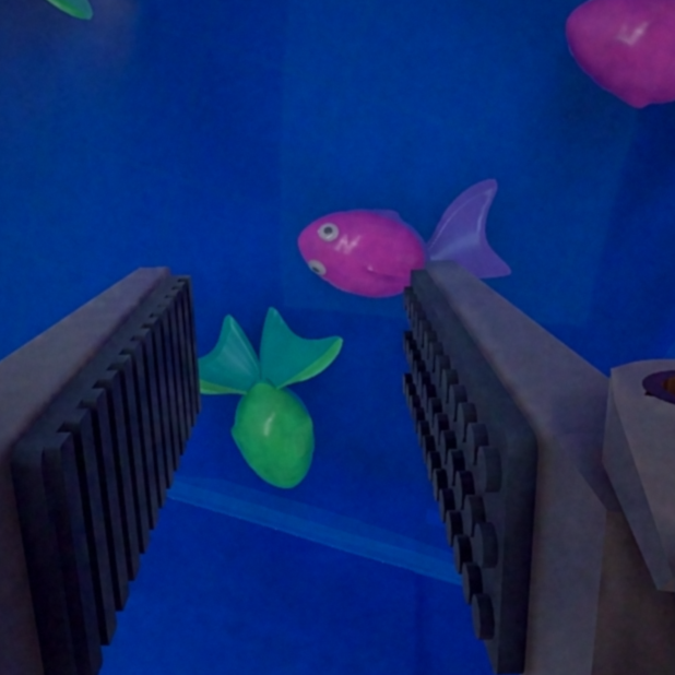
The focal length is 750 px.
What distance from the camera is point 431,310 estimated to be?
8.1cm

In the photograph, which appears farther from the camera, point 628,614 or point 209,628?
point 209,628

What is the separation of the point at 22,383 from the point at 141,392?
0.047ft

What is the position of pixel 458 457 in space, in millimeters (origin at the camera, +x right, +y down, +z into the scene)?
(10, 10, 64)

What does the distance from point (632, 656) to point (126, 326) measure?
0.06 meters

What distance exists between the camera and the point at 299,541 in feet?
0.55

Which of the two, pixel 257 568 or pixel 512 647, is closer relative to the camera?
pixel 512 647

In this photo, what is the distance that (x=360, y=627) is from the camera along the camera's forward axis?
0.15 metres

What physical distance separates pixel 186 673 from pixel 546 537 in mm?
108

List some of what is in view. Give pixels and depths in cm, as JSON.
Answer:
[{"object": "pink toy fish", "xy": [646, 58], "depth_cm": 11.7}, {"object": "green toy fish", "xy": [261, 429], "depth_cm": 15.4}]

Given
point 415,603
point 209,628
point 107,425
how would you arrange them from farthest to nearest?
point 415,603, point 209,628, point 107,425

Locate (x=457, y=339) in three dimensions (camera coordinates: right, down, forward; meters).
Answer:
(0.011, 0.000, 0.069)

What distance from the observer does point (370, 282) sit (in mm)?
139

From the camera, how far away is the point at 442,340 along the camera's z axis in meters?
0.07

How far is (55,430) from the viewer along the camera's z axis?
5.1 centimetres

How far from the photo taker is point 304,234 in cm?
13.8

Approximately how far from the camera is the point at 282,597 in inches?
6.07
